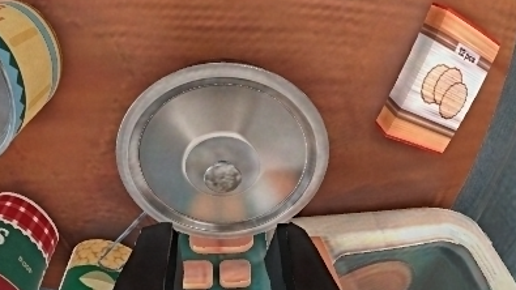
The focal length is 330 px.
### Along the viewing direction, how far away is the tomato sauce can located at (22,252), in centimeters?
17.7 cm

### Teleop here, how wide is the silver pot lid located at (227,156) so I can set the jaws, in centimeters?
9.8 cm

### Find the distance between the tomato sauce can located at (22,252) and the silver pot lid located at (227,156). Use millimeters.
148 mm

